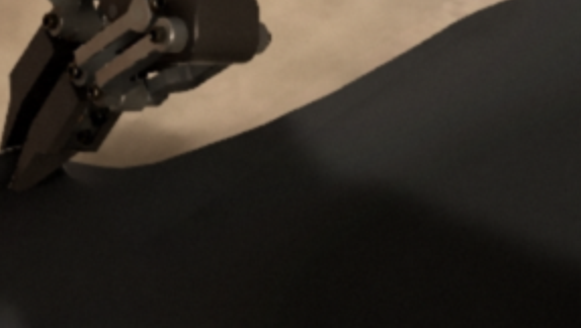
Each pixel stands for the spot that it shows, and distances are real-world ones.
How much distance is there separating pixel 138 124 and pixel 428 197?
0.116 m

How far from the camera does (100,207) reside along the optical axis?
60.7 cm

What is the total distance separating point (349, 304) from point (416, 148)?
81 mm

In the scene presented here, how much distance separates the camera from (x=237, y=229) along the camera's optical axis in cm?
62.4

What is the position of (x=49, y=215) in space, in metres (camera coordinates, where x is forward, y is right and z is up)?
(0.598, -0.083, -0.018)

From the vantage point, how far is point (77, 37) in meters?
0.556

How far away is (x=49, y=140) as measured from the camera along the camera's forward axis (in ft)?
1.828

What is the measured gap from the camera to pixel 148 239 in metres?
0.614

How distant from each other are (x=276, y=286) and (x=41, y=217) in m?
0.085

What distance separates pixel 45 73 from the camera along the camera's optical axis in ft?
1.844

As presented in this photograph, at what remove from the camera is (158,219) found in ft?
2.030

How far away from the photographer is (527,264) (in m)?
0.631

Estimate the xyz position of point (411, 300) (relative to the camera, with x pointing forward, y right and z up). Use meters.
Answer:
(0.614, 0.043, -0.048)

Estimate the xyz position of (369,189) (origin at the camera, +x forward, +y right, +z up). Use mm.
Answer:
(646, 29, -9)

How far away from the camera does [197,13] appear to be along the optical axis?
1.622 ft
